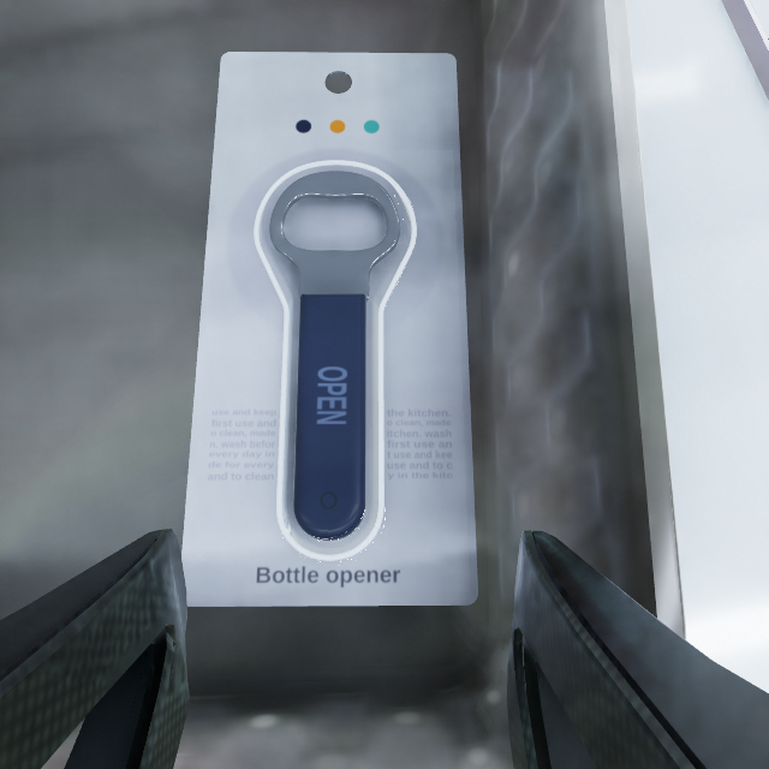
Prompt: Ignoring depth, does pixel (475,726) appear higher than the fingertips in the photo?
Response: No.

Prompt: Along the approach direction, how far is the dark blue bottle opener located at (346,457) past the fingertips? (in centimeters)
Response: It's 7.3 cm.

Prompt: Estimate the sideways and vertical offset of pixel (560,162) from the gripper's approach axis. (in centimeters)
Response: In the gripper frame, pointing the fingers straight at pixel (560,162) calls for a shift of 4.4 cm right and 3.8 cm up.

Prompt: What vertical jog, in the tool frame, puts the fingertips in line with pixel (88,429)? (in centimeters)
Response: The up/down move of the end effector in its own frame that lines it up with pixel (88,429) is 2.7 cm down.

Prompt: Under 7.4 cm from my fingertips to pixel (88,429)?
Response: no

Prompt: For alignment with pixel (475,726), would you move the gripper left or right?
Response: The answer is right.

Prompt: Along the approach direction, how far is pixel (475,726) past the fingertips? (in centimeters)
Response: 2.4 cm along the approach axis.

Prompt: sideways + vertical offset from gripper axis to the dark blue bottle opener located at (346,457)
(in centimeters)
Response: Move the gripper 0.4 cm left and 2.8 cm down.

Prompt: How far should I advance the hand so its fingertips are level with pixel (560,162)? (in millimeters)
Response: Around 90 mm forward.

